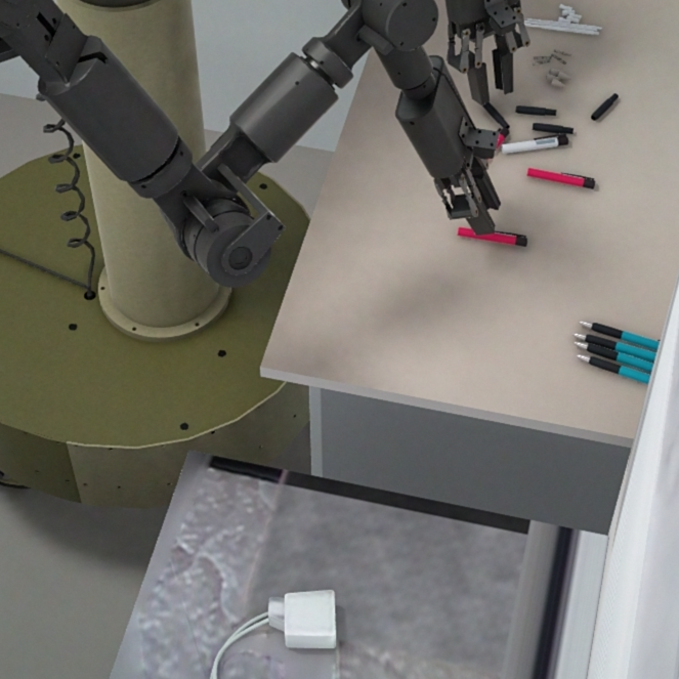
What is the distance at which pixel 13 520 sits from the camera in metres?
2.51

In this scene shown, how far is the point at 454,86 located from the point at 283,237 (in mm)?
691

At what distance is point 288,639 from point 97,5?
0.73 metres

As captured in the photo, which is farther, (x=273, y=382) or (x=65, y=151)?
(x=65, y=151)

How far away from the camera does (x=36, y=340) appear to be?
2280 mm

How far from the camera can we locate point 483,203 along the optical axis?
1.82 metres

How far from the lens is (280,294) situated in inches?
91.64

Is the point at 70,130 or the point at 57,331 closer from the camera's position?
the point at 57,331

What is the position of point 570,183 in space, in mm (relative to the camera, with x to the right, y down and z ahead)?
(278, -187, 1932)

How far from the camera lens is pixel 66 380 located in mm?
2239

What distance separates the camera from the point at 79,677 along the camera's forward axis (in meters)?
2.36

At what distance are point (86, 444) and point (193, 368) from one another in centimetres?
18.6

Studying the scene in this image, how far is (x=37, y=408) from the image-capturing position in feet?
7.26

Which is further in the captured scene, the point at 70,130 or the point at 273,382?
the point at 70,130

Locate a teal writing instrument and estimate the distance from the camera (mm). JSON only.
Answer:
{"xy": [627, 358], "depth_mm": 1773}

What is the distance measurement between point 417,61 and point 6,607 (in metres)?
1.18

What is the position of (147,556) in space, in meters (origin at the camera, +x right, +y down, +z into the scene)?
(-0.294, 0.333, 2.477)

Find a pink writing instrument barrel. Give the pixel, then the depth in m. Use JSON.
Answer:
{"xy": [510, 241], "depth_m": 1.875}

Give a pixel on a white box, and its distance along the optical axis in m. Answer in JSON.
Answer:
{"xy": [308, 627], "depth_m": 1.739}

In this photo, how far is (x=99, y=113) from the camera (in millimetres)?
1419
